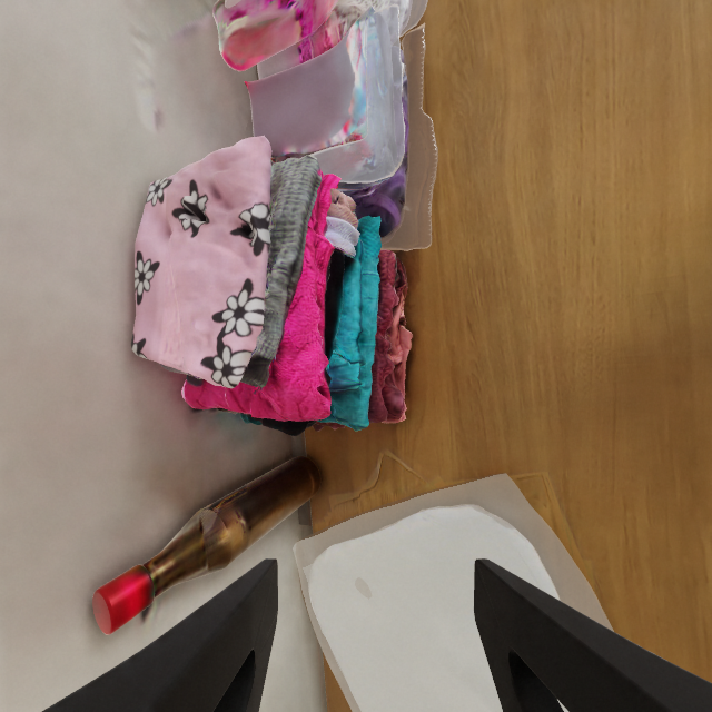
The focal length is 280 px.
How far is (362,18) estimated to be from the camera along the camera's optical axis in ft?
0.848

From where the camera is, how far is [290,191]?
19.8 centimetres

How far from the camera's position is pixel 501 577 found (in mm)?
53

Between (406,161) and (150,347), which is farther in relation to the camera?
(406,161)

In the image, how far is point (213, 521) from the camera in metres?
0.259

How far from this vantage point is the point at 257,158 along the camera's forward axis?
20.1cm

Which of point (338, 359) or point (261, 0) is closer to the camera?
point (338, 359)

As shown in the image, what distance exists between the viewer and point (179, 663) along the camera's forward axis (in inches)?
1.24

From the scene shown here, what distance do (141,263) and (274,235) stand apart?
0.126 metres

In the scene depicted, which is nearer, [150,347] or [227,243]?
[227,243]

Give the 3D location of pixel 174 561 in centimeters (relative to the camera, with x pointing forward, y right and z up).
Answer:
(23.1, -14.8, -16.7)

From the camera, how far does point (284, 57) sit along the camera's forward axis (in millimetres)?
331

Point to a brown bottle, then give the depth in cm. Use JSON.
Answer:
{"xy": [199, 546], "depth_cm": 24.3}

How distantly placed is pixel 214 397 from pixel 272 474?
144mm

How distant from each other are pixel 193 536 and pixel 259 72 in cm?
51.9

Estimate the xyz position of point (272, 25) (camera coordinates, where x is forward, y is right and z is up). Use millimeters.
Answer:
(298, -88, 348)

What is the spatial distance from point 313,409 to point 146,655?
178mm

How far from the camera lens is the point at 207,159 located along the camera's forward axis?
213 mm
